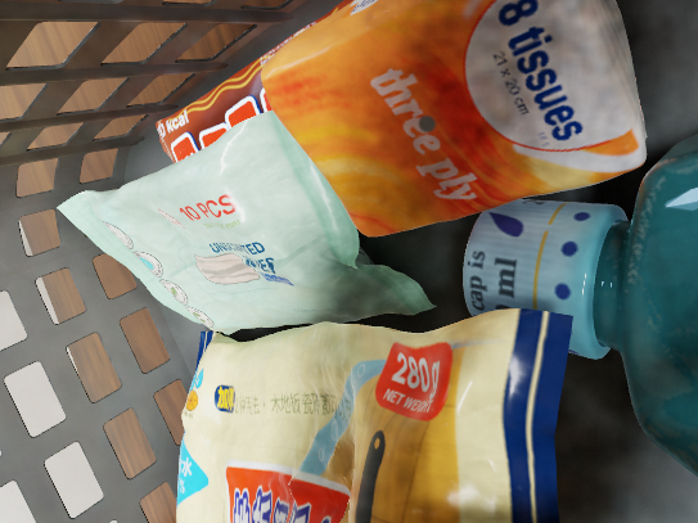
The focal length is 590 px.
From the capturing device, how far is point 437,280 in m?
0.186

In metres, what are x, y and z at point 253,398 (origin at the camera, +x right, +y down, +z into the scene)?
(-0.031, 0.046, 0.213)

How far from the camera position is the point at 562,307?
11.7cm

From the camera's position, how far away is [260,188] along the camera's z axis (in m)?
0.166

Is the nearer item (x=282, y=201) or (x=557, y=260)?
(x=557, y=260)

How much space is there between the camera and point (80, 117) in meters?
0.194

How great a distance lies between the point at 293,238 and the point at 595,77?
0.320 feet

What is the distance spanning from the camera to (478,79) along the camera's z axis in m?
0.109

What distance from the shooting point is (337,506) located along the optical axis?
0.161 metres

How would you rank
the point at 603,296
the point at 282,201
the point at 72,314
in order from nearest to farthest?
the point at 603,296
the point at 282,201
the point at 72,314

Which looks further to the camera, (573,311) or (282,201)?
(282,201)

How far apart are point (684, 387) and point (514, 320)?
1.30 inches

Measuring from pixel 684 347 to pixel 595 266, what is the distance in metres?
0.022

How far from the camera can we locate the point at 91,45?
146 millimetres

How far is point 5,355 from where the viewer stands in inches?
9.56

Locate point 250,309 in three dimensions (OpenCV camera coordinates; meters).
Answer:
(-0.034, 0.016, 0.217)

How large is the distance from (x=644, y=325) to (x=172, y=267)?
17.0 centimetres

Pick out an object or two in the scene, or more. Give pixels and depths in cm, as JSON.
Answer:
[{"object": "light teal wipes pack", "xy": [275, 246], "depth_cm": 17.1}, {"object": "orange tissue pack", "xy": [391, 115], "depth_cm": 12.3}]
